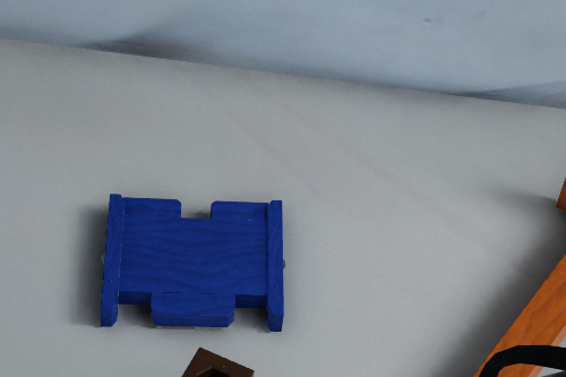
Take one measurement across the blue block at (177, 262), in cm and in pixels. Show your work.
Physical size: about 8.6 cm
Opposite edges: (102, 260), (285, 265)
Size in pixels = sqrt((285 - 102)^2 + (265 - 260)^2) = 183 px
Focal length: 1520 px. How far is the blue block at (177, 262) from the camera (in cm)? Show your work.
Depth = focal length * physical size / size in pixels = 1520 * 8.6 / 183 = 71.4 cm
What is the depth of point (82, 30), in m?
0.824
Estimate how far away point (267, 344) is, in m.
0.713
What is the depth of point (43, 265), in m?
0.727
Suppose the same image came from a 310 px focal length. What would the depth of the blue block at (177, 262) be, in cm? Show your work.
Depth = focal length * physical size / size in pixels = 310 * 8.6 / 183 = 14.6 cm
